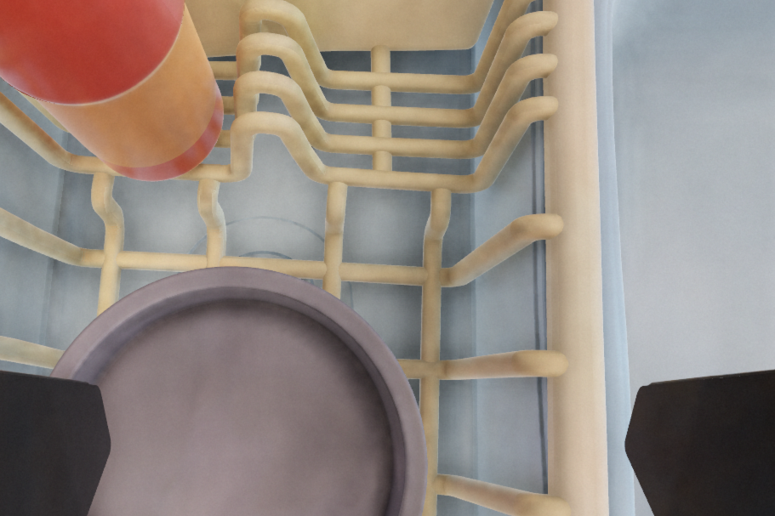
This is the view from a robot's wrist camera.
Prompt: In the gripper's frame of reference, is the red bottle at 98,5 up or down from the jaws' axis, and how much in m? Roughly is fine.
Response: up 0.05 meters

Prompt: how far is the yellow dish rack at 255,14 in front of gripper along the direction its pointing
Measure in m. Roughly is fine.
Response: 0.08 meters

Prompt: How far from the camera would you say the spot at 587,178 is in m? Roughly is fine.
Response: 0.14 meters

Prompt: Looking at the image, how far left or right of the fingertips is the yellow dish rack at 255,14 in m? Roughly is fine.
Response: left 0.02 meters

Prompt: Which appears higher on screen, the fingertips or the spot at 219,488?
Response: the fingertips

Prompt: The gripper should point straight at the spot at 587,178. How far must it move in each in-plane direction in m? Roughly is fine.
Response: right 0.04 meters, up 0.02 meters

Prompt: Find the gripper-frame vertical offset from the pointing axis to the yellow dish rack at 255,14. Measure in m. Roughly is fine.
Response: up 0.04 meters

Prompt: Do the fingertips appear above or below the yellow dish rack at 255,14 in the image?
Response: below

